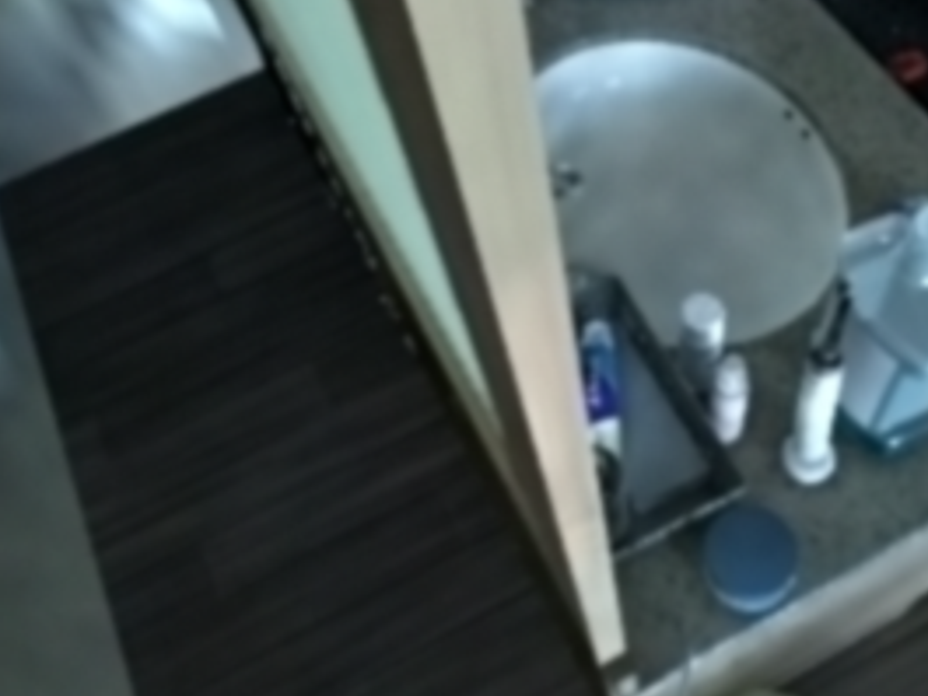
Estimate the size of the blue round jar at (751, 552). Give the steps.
True size ≈ 8.1 cm
Endpoints: (751, 507), (751, 611)
Size in the image = 611 - 507 = 104 px
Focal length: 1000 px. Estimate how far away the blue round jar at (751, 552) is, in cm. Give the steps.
Distance = focal length * true size / size in the image = 1000 * 8.1 / 104 = 77.9 cm
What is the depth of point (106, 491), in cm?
194.3
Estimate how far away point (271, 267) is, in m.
2.157
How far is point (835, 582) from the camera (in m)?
0.822
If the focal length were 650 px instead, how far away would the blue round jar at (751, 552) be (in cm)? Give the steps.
Distance = focal length * true size / size in the image = 650 * 8.1 / 104 = 50.6 cm
